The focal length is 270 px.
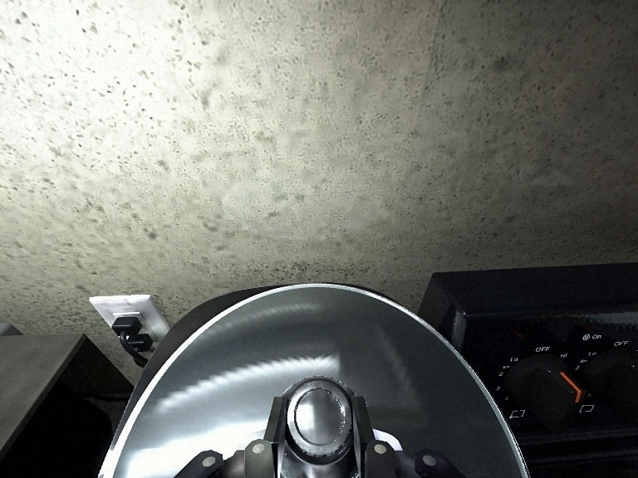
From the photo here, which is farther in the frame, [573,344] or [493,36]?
[573,344]

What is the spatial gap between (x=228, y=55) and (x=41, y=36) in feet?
0.386

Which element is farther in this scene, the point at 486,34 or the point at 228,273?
the point at 228,273

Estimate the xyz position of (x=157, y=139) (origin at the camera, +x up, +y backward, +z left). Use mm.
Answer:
(81, -217, 131)

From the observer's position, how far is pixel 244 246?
29.2 centimetres

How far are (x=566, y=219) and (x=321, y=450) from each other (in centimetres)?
34.5

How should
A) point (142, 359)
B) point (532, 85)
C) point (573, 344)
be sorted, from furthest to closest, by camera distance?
point (142, 359) → point (573, 344) → point (532, 85)

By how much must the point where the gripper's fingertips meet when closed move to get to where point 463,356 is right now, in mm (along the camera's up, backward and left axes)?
(5, -62, -120)

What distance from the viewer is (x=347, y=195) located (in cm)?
26.1

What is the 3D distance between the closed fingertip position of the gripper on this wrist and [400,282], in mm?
219

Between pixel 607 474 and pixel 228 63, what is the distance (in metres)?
0.655

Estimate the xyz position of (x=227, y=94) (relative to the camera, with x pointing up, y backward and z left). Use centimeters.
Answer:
(10.9, -20.1, 6.9)

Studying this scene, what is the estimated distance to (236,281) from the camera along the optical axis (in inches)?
12.79

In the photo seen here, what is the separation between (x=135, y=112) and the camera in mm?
204

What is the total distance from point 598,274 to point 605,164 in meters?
0.107

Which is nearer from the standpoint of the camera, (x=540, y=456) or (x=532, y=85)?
(x=532, y=85)

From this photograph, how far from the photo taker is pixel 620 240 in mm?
324

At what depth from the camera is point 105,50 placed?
18.0 cm

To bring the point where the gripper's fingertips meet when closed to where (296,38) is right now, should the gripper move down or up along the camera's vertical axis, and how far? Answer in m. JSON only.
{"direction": "up", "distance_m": 0.241}

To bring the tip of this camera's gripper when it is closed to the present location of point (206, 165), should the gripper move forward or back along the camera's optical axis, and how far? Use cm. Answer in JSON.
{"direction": "forward", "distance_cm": 7.4}

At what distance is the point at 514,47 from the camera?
194mm

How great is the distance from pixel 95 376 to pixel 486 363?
1.266ft

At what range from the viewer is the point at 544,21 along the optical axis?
0.609 ft

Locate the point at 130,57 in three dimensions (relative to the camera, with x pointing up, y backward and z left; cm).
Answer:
(12.5, -18.3, 12.9)

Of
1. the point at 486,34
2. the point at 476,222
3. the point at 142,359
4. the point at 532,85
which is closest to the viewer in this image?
the point at 486,34

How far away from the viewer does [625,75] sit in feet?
0.691

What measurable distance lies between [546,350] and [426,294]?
10.5 cm
